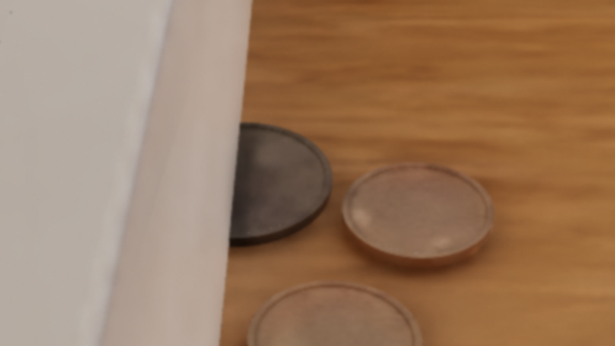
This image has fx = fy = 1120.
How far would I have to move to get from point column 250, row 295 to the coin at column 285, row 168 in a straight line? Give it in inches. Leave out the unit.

0.9

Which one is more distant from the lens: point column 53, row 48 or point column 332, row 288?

point column 332, row 288

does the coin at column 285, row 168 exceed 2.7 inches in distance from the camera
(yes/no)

yes

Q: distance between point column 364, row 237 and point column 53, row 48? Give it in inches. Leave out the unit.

2.9

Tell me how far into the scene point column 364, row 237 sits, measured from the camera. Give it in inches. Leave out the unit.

5.5

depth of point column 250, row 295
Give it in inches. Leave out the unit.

5.4

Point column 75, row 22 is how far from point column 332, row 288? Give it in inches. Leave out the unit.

2.6

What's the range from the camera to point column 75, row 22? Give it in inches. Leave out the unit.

3.0

